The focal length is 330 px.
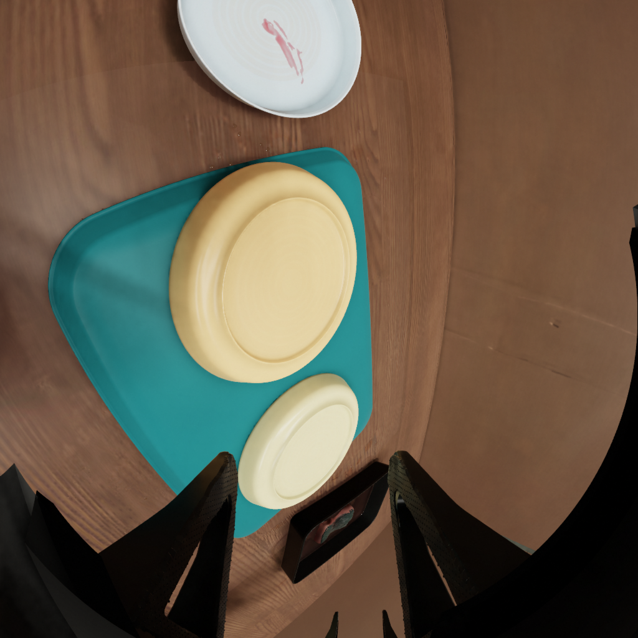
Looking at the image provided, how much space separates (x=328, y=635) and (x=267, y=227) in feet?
1.712

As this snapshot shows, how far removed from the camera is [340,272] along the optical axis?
0.290 metres

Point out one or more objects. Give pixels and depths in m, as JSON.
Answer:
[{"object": "pale yellow plate", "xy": [318, 429], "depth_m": 0.343}, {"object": "dark tray", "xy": [303, 529], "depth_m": 0.424}]

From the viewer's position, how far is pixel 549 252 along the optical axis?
17.86 inches

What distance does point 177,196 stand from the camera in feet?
0.622

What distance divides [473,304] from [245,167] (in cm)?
54.2

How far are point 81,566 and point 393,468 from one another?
0.341 feet

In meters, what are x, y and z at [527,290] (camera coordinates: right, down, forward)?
(0.377, -0.052, 0.511)

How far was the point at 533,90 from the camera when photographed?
346 millimetres

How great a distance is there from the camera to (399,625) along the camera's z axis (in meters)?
0.646

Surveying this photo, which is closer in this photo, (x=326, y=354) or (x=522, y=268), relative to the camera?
(x=326, y=354)

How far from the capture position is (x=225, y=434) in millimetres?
273

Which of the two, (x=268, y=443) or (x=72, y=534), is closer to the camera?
(x=72, y=534)

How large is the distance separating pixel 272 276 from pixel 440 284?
1.469ft

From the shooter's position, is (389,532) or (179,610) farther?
(389,532)

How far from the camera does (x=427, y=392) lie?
0.735m

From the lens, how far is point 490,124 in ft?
1.401

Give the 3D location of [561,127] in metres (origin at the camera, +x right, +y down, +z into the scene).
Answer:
(0.371, -0.294, 0.346)
